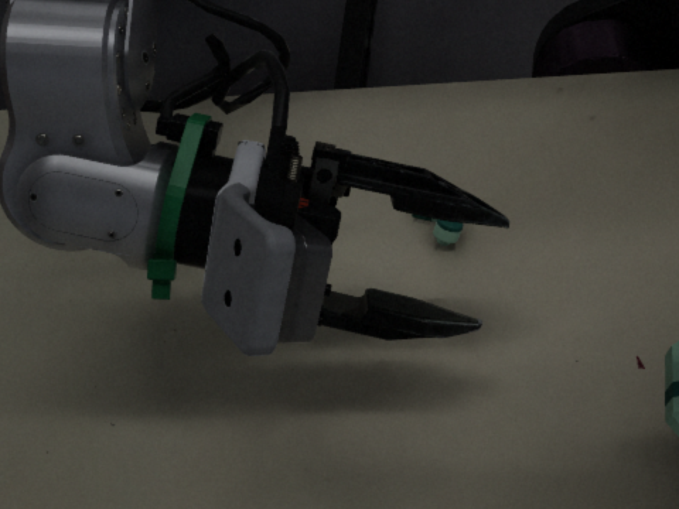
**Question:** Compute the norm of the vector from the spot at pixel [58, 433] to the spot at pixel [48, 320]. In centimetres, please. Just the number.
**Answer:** 6.9

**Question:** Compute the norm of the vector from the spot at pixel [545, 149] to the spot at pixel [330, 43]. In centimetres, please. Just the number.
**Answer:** 111.4

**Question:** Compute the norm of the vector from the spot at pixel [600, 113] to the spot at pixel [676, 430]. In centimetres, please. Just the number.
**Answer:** 21.6

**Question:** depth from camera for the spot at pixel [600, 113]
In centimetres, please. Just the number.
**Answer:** 50.4

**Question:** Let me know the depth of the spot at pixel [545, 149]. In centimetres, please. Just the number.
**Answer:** 50.3

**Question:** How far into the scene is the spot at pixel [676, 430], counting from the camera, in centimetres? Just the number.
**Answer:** 34.2

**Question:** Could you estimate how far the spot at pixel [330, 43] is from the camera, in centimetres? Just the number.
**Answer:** 156.7

